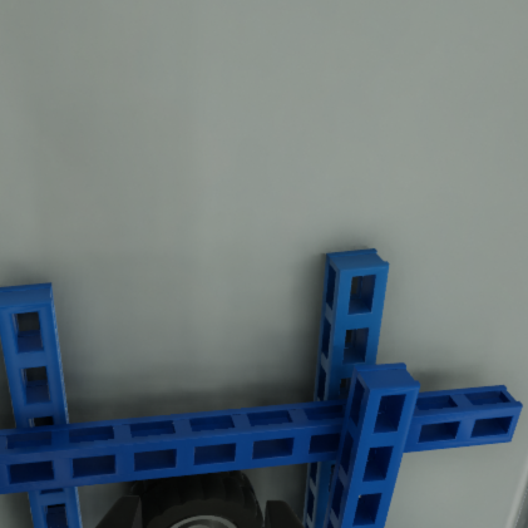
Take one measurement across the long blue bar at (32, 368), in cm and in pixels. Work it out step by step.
Real size ≈ 2.6 cm
Endpoints: (22, 284), (38, 417)
Apparent size = √((38 − 22)² + (417 − 284)²) = 134 px
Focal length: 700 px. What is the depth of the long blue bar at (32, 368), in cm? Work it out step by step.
Distance from the camera = focal length × real size ÷ apparent size = 700 × 2.6 ÷ 134 = 13.6 cm
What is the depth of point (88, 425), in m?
0.135
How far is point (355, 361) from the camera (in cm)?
14.0
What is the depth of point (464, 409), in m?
0.141
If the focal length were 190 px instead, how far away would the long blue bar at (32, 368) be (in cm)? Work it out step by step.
Distance from the camera = focal length × real size ÷ apparent size = 190 × 2.6 ÷ 134 = 3.7 cm
